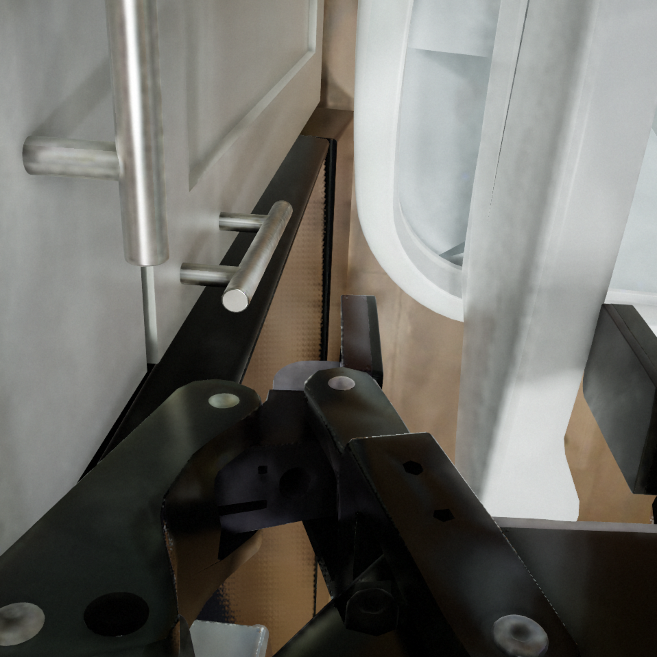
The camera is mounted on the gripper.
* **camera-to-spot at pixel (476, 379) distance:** 221 mm
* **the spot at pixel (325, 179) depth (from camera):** 746 mm
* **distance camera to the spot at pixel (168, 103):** 311 mm
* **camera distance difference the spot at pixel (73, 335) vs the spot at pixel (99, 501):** 145 mm
